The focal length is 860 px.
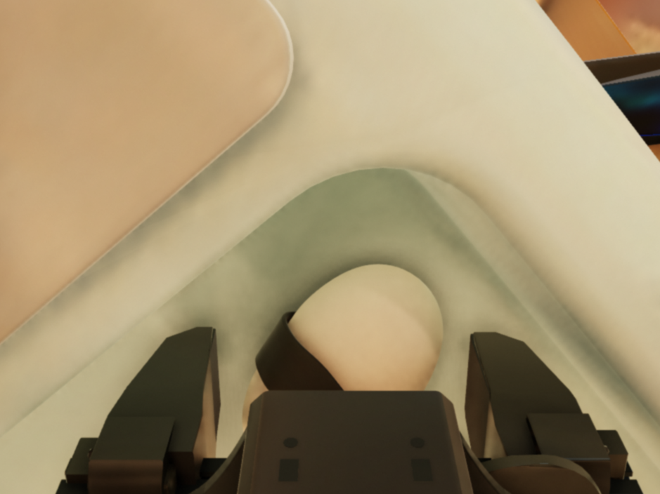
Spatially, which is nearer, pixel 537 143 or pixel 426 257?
pixel 537 143

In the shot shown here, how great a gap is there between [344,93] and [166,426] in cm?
6.4

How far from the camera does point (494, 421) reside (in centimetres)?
15.0

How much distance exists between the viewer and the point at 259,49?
12.4cm

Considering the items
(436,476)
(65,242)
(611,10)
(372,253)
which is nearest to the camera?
(436,476)

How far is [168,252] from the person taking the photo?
139 mm

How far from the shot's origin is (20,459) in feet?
0.683

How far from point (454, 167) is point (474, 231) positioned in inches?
1.49

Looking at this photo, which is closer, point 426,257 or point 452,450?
point 452,450

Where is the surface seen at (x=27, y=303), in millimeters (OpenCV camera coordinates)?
(-46, 9, 132)

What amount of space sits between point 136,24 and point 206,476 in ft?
0.256

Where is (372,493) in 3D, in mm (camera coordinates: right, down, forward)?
(5, 29, 98)

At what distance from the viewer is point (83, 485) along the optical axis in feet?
0.478

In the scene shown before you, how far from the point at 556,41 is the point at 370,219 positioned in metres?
0.074

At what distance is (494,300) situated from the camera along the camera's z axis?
0.662 ft

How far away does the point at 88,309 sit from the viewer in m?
0.141

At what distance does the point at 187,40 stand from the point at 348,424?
2.33 inches

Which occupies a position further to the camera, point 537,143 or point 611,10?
point 611,10

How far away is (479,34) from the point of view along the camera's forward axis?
0.133 meters

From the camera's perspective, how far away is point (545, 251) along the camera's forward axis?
0.141m

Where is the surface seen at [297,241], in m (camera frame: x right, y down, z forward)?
(-0.007, -0.001, 0.198)

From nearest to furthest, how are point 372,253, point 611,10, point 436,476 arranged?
point 436,476 → point 372,253 → point 611,10

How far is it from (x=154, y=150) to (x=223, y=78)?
0.015 metres
